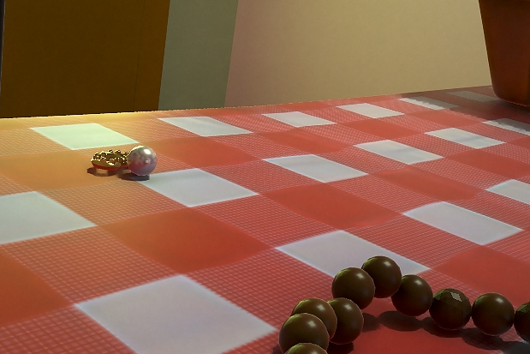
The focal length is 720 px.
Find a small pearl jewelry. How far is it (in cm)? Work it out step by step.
Position in the image: (145, 160)
Opposite edges: (90, 160), (157, 160)
Size in the image = 157 − 90 = 67 px
Real size ≈ 1.8 cm
Distance from the camera = focal length × real size ÷ size in the image = 720 × 1.8 ÷ 67 = 19.3 cm
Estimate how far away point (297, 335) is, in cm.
10.7
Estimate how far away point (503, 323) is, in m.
0.13
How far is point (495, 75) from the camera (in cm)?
40.1
